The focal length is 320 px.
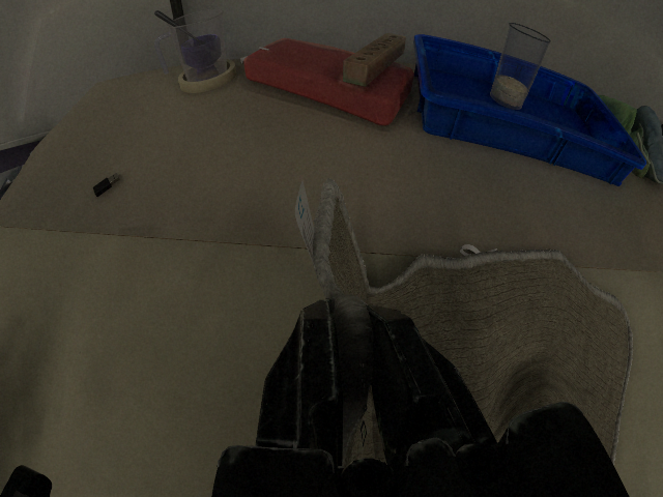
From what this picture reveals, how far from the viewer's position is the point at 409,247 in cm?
26.6

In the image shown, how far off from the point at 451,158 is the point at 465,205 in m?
0.072

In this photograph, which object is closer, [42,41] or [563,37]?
[563,37]

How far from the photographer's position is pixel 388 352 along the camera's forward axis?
0.065m

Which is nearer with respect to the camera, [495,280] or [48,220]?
[495,280]

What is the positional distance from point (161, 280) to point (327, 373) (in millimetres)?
239

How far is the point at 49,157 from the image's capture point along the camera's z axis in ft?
1.164

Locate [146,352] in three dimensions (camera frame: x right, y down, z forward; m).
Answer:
(-0.145, 0.081, 0.209)

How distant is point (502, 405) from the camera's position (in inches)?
6.94

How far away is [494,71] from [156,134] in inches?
21.79

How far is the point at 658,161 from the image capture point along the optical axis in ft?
1.050

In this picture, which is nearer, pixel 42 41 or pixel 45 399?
pixel 45 399

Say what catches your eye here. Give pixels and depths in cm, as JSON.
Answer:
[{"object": "clear plastic jug", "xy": [191, 36], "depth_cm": 34.9}, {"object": "tan wooden block", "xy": [373, 63], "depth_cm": 33.1}, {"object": "clear tall cylinder", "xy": [515, 61], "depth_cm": 35.0}, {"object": "red flat block", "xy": [379, 98], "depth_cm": 33.3}, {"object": "blue plastic bin", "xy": [565, 105], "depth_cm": 44.8}]

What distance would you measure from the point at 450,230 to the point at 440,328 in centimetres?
11.2

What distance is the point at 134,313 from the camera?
0.226 m

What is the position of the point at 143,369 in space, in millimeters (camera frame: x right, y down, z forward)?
(-145, 93, 201)

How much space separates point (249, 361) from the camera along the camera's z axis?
0.691ft

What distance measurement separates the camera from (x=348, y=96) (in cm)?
35.3
